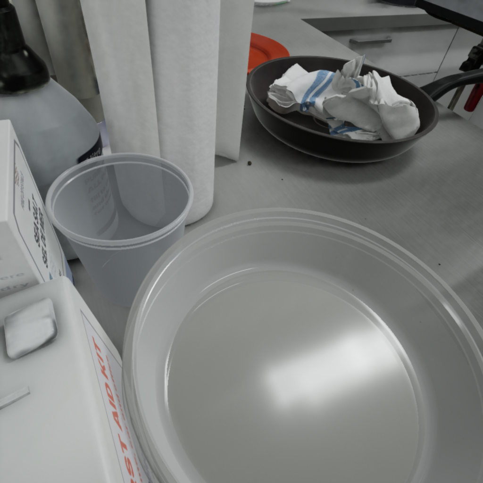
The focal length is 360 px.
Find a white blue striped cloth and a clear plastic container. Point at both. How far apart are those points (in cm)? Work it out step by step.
White blue striped cloth: at (374, 95), depth ≈ 49.1 cm
Clear plastic container: at (136, 209), depth ≈ 36.2 cm
Difference across the image ≈ 33.5 cm
Depth difference = 49.1 − 36.2 = 12.9 cm
Straight-line distance = √(difference across the image² + depth difference²) = √(33.5² + 12.9²) = 35.9 cm
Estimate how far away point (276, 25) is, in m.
0.990
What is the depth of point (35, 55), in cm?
27.3
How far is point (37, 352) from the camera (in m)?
0.175
